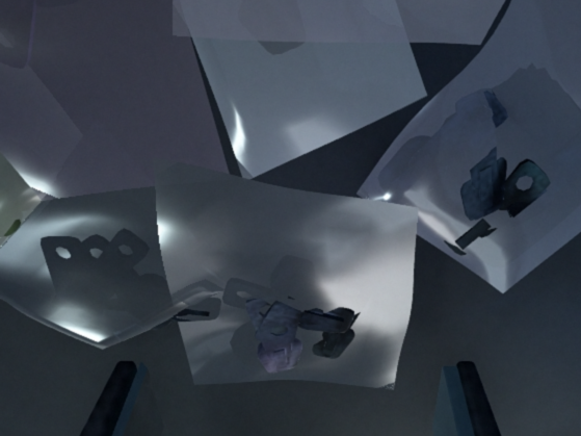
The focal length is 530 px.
- Does the end effector need a leftward or rightward shift to align with the point at (443, 266)?
- right
- How long is a straight line from the fingertips to the hardware packet at pixel (274, 257)?
- 0.036 m
- The point at (197, 387) is on the left or the right of the end effector?
- left
- Does the TCP fall short of the point at (443, 266) after 0.04 m along its heading? Reply YES or NO.
- NO
- In the direction the gripper is pointing, how far off is the point at (197, 387)?
- 0.014 m
